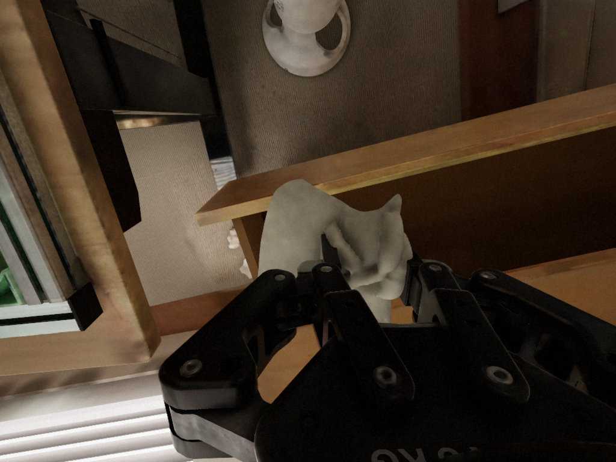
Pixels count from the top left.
**Question:** What's the range from the camera to the white fan at (298, 46)?
**Answer:** approx. 31.6 inches

**Question:** What's the range from the camera to the spot at (381, 281)?
**Answer:** approx. 6.0 inches

**Question:** What's the range from the camera to the spot at (319, 275)?
**Answer:** approx. 4.6 inches

**Question:** What's the range from the camera to the spot at (27, 334)?
**Answer:** approx. 12.4 inches

**Question:** What's the range from the camera to the spot at (200, 53)?
**Answer:** approx. 31.7 inches

**Question:** What's the range from the camera to the spot at (161, 111)?
**Answer:** approx. 19.9 inches

**Question:** Depth reading at the spot at (347, 251)?
**Answer:** approx. 5.8 inches

